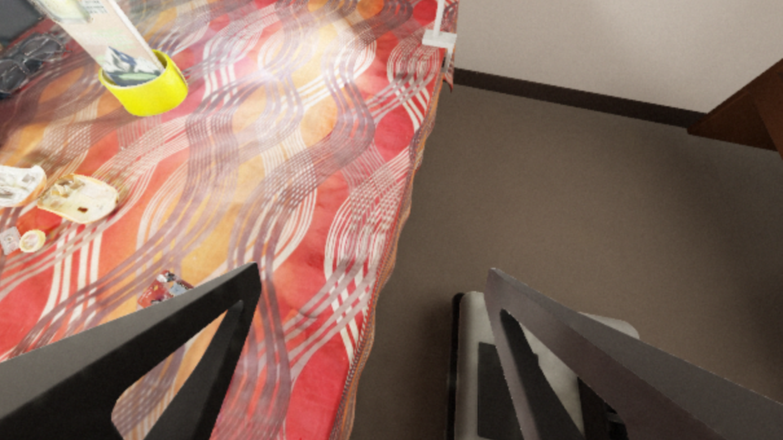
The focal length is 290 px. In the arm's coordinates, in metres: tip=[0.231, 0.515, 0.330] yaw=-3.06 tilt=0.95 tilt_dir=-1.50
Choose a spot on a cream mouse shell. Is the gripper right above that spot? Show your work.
Cream mouse shell: pixel (65, 192)
Going straight down, the gripper lands at: (372, 337)
Error right in the image: about -0.382 m
Error up in the image: about 0.140 m
Image right, in the arm's axes = (cos(yaw), sin(yaw)) = (cos(-3.06), sin(-3.06)) = (-0.997, -0.082)
Image up, in the arm's axes = (-sin(yaw), cos(yaw)) = (0.082, -0.997)
Move = error right * image right + error up * image up = -0.382 * (-0.997, -0.082) + 0.140 * (0.082, -0.997) = (0.392, -0.108) m
Goal = tip + move = (0.231, 0.515) + (0.392, -0.108) = (0.623, 0.407) m
Length of the move = sqrt(0.392^2 + (-0.108)^2) = 0.407 m
Lined up (within 0.02 m)? 0.407 >= 0.02, so no
